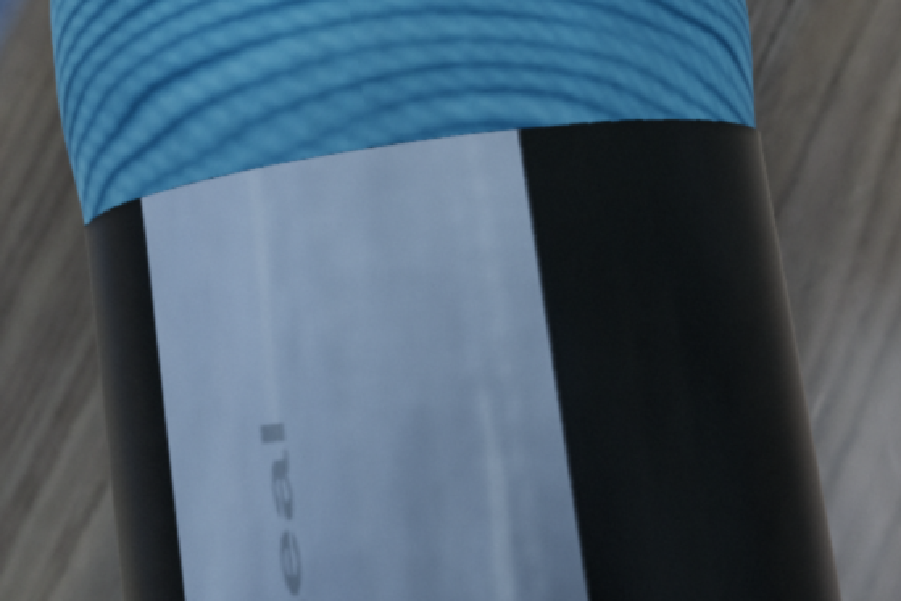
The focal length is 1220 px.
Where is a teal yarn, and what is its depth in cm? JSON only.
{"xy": [569, 426], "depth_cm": 14.2}
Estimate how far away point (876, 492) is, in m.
0.230
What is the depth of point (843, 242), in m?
0.236
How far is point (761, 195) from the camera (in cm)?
17.3
